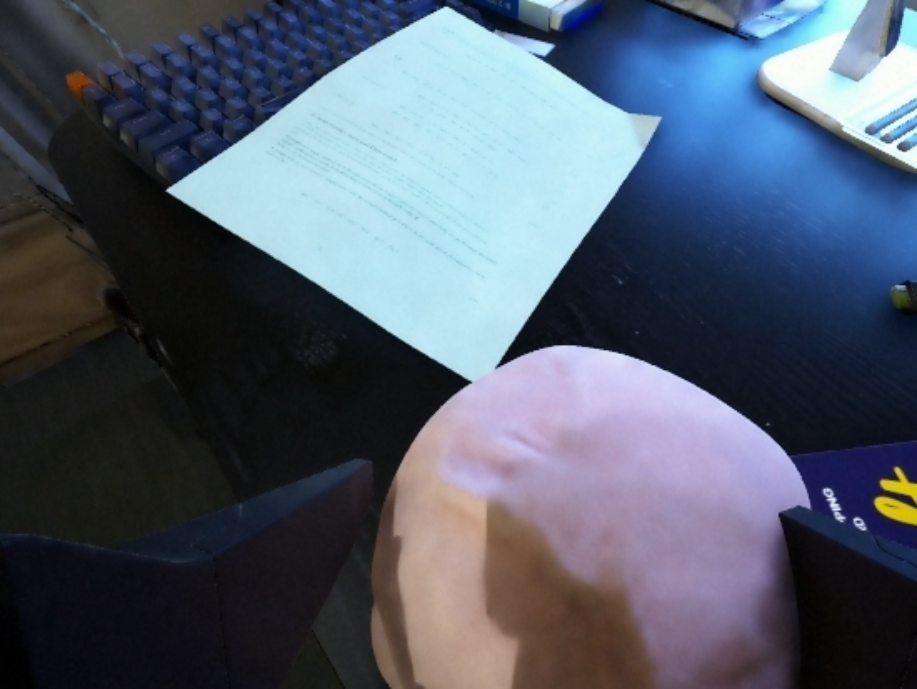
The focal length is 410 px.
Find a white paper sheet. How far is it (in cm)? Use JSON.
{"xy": [450, 115], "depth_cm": 30.6}
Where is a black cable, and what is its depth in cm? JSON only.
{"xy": [906, 299], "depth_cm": 24.7}
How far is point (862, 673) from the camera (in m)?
0.064
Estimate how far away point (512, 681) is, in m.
0.071
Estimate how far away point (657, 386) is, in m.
0.105
